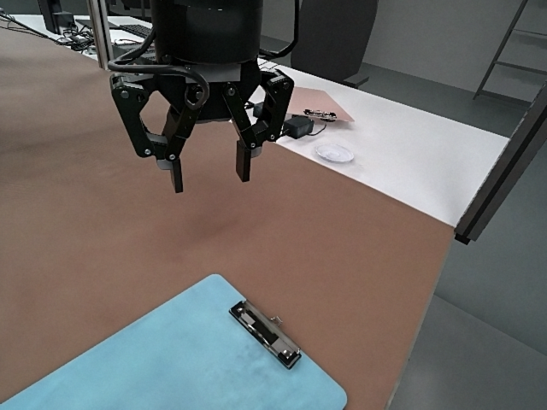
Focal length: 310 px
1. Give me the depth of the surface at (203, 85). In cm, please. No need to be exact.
16cm from the camera.
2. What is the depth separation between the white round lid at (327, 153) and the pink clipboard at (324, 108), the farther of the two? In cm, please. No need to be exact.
The pink clipboard at (324, 108) is farther by 20cm.
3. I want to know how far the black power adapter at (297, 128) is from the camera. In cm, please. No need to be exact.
Its depth is about 84cm.
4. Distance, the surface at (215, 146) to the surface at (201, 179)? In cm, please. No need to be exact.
Straight line: 15cm.
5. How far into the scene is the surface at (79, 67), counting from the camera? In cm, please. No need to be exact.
That's 110cm.
